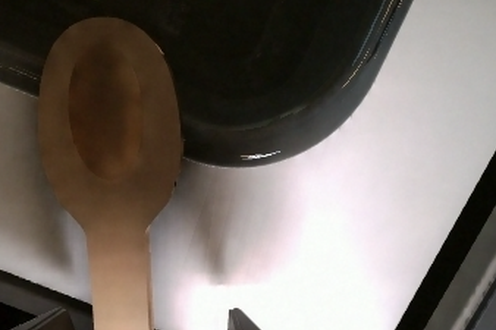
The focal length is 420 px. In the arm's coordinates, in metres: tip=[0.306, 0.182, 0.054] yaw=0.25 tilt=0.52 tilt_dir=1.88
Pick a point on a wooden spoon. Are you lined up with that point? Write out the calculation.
Wooden spoon: pixel (104, 96)
Where the gripper would land: (158, 294)
Gap right in the image ~ -0.011 m
Gap up in the image ~ 0.058 m
Image right, in the arm's axes = (cos(yaw), sin(yaw)) = (cos(0.25), sin(0.25)) = (0.969, 0.247)
Image up, in the arm's axes = (-sin(yaw), cos(yaw)) = (-0.247, 0.969)
Move = gap right * image right + gap up * image up = -0.011 * (0.969, 0.247) + 0.058 * (-0.247, 0.969) = (-0.025, 0.053) m
Target = tip + move = (0.306, 0.182) + (-0.025, 0.053) = (0.281, 0.235) m
Distance to move = sqrt((-0.025)**2 + 0.053**2) = 0.059 m
Lined up (within 0.02 m)? 0.059 >= 0.02, so no
